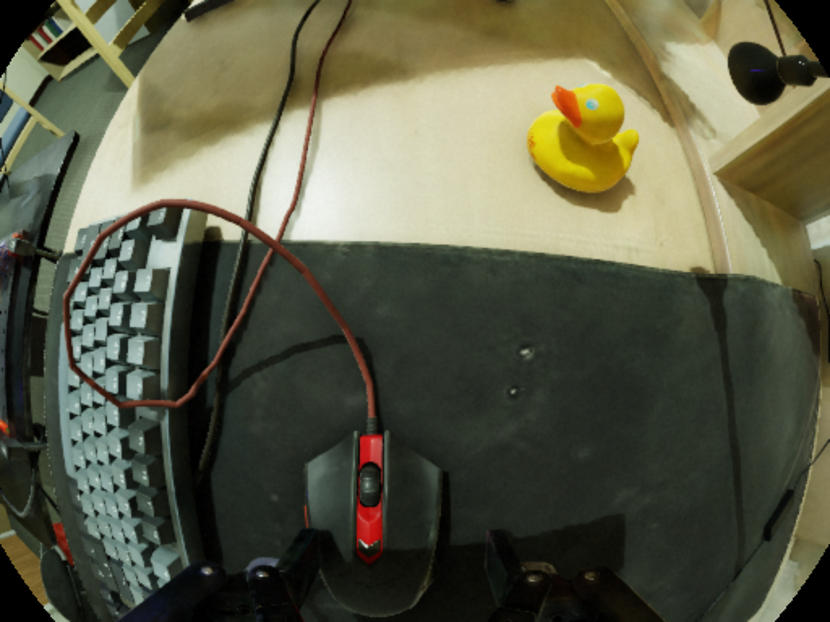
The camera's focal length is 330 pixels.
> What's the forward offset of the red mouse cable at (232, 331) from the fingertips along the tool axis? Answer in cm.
2.4 centimeters
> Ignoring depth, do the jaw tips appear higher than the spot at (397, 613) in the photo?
yes
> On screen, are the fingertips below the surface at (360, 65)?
yes
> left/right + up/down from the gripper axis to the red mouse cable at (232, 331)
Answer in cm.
left 9.5 centimeters, up 9.8 centimeters
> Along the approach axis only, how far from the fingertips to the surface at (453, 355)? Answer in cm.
3.2 centimeters
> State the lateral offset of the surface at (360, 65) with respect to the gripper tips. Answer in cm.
left 3.7 centimeters
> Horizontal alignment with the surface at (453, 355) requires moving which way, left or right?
right
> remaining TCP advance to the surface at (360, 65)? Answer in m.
0.037 meters
